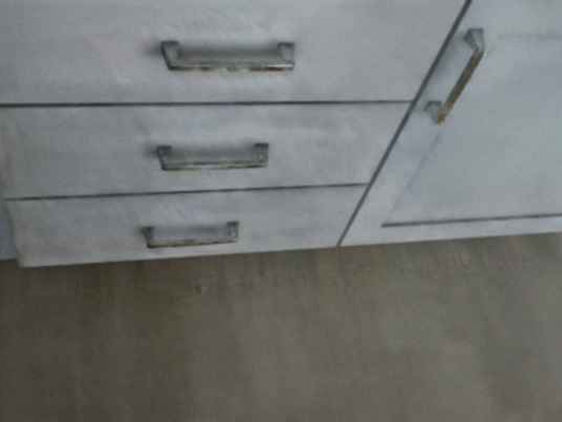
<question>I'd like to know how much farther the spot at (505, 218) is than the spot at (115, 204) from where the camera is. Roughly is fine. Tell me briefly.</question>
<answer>From the viewpoint, the spot at (505, 218) is farther than the spot at (115, 204) by approximately 28cm.</answer>
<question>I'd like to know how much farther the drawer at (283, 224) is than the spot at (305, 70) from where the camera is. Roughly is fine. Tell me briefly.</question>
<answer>From the viewpoint, the drawer at (283, 224) is farther than the spot at (305, 70) by approximately 31cm.</answer>
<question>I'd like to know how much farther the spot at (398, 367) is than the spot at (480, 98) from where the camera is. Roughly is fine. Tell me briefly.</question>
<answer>From the viewpoint, the spot at (398, 367) is farther than the spot at (480, 98) by approximately 32cm.</answer>
